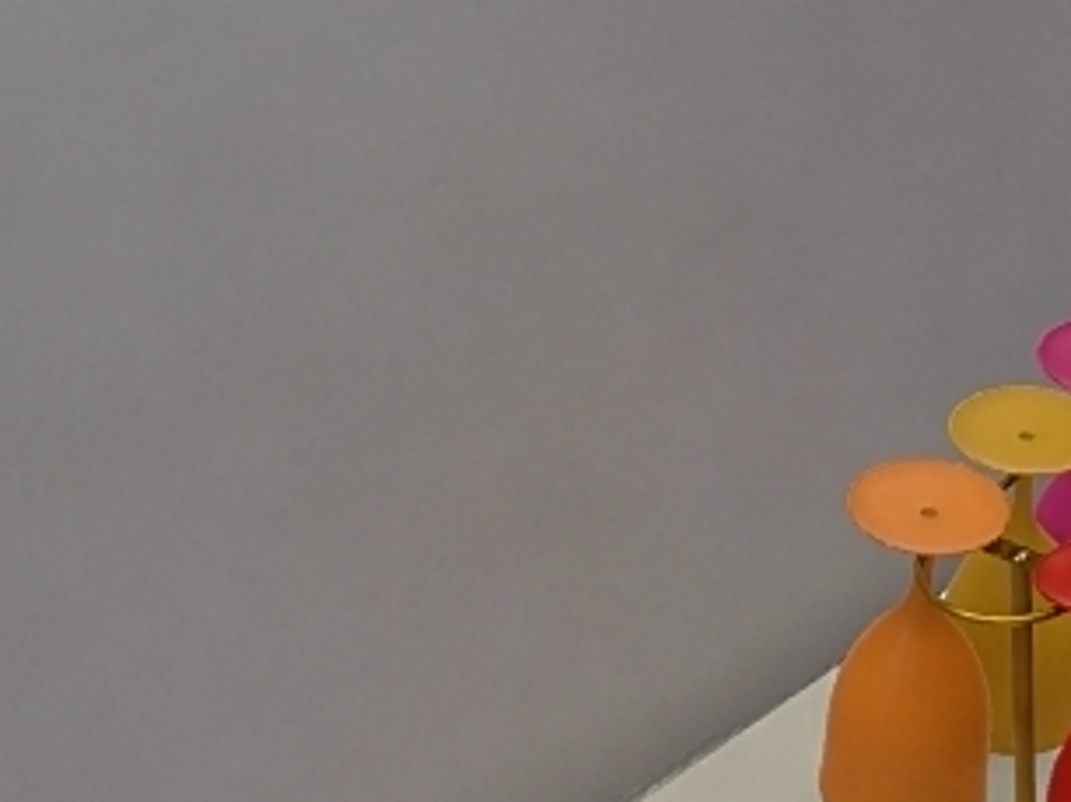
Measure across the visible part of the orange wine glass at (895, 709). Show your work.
Real size ≈ 7.5 cm
Edges: (829, 709), (989, 709)
Size in the image = 989 − 829 = 160 px
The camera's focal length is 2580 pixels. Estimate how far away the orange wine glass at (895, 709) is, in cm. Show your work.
Distance from the camera = focal length × real size / size in the image = 2580 × 7.5 / 160 = 120.9 cm
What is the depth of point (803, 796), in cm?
152.6
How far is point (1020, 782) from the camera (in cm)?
120.7
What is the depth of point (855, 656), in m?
1.21
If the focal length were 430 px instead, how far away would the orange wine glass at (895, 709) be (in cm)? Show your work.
Distance from the camera = focal length × real size / size in the image = 430 × 7.5 / 160 = 20.2 cm
